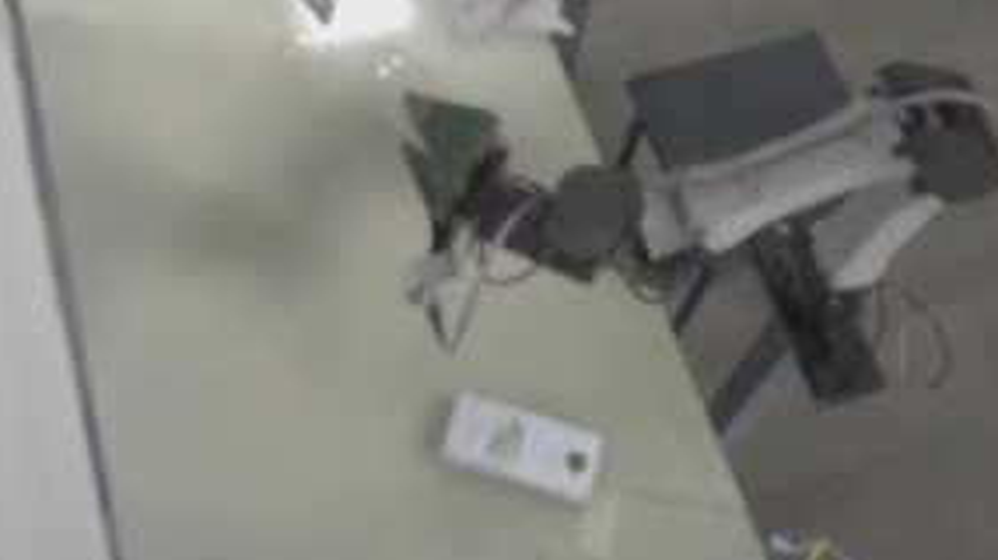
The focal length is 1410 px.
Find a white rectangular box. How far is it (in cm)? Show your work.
Location: (530, 439)
Endpoints: (452, 423), (594, 471)
Size in the image = sqrt((594 - 452)^2 + (471 - 423)^2) = 150 px
Physical size ≈ 14.5 cm
Depth = focal length * physical size / size in the image = 1410 * 14.5 / 150 = 136.3 cm
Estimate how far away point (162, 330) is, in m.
1.44
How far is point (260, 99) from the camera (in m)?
1.58
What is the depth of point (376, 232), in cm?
150.8
